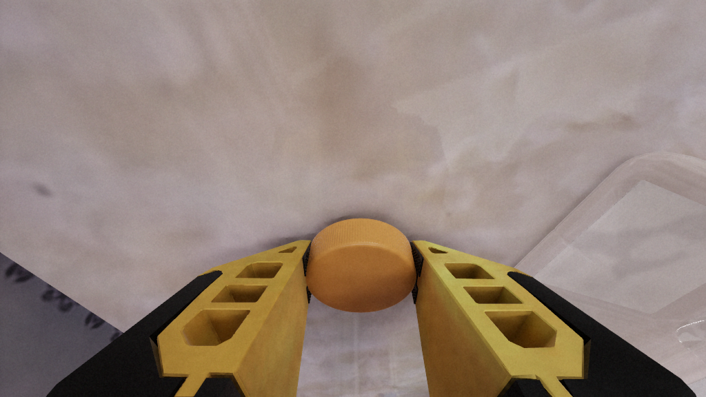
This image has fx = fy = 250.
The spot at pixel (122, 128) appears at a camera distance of 8.1 cm.
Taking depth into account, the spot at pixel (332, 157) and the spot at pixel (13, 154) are 11.0 cm apart.
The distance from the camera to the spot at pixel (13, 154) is 8.6 cm.
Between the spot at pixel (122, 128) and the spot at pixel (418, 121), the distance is 9.6 cm.
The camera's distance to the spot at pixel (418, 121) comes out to 8.0 cm.
